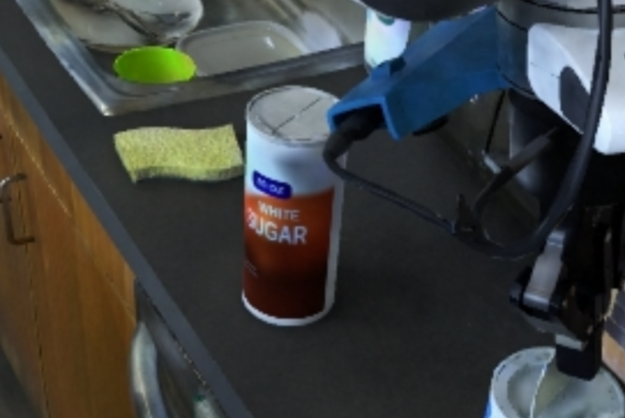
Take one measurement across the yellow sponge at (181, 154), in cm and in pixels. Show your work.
Physical span: about 11.0 cm
Edges: (120, 158), (239, 151)
Span in the image = sqrt((239 - 120)^2 + (158 - 151)^2) = 119 px
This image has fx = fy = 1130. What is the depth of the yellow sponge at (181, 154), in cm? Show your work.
Distance from the camera = focal length * physical span / span in the image = 1130 * 11.0 / 119 = 104.5 cm
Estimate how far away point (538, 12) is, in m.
0.477
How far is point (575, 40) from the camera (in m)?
0.469
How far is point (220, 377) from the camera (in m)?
0.884
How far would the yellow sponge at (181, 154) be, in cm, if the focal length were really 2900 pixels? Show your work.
Distance from the camera = focal length * physical span / span in the image = 2900 * 11.0 / 119 = 268.1 cm
